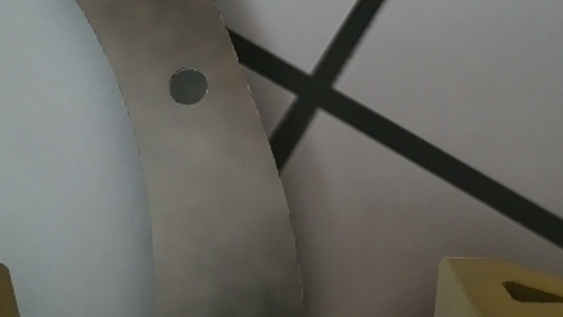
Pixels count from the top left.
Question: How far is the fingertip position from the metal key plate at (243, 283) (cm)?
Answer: 2.3 centimetres

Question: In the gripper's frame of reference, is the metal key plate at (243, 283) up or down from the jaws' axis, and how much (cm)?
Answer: down: 1.4 centimetres

